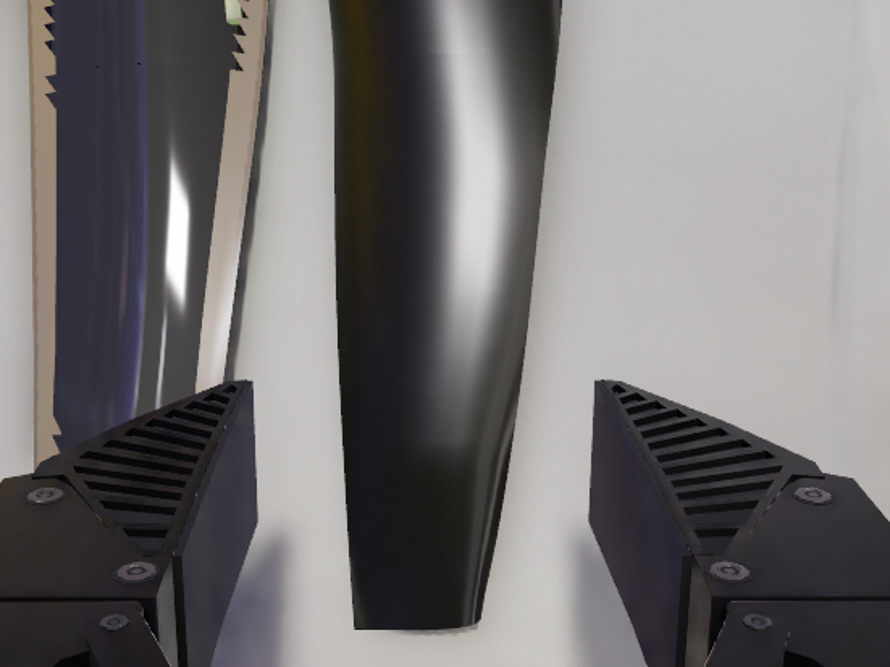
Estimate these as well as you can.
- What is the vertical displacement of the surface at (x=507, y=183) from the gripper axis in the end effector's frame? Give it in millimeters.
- 37 mm up in the tool frame.
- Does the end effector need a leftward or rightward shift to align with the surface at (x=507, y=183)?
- The surface at (x=507, y=183)? right.
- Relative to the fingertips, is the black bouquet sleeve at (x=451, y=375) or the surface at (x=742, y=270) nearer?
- The answer is the black bouquet sleeve at (x=451, y=375).
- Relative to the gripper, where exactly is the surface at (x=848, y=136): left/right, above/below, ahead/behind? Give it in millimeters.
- The move is 108 mm to the right, 46 mm up and 91 mm forward.
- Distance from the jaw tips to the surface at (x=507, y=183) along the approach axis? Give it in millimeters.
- About 71 mm, forward only.
